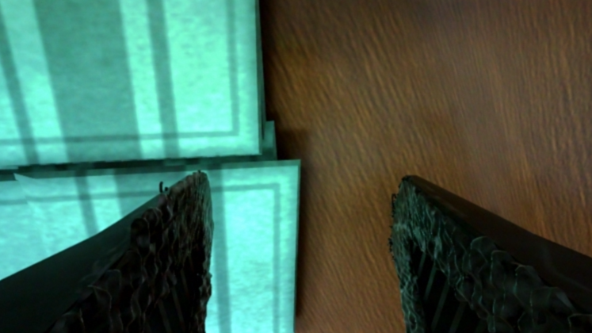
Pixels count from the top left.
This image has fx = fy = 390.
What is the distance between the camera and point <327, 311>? About 16.1 centimeters.
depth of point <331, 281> About 15.5 centimeters.
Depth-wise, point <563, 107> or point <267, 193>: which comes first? Point <267, 193>.
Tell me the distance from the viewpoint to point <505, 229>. About 5.1 centimeters.
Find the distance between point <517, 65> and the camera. About 13.4 centimeters.
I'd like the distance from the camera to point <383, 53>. About 12.4 centimeters.
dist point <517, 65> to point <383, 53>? About 5.0 centimeters.
